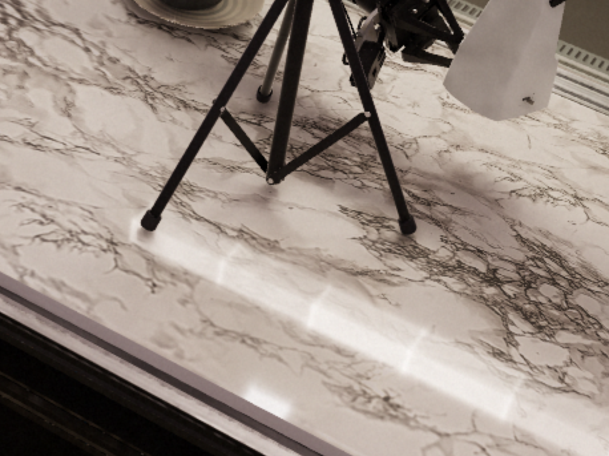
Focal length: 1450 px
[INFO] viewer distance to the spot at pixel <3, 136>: 1.66 m.
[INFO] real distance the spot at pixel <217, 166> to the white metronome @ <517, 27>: 0.38 m.
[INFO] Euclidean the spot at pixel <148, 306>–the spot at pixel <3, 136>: 0.31 m.
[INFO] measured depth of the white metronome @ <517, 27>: 1.60 m.
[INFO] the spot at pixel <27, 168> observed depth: 1.63 m.
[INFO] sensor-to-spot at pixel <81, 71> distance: 1.78 m.
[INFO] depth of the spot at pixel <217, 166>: 1.68 m.
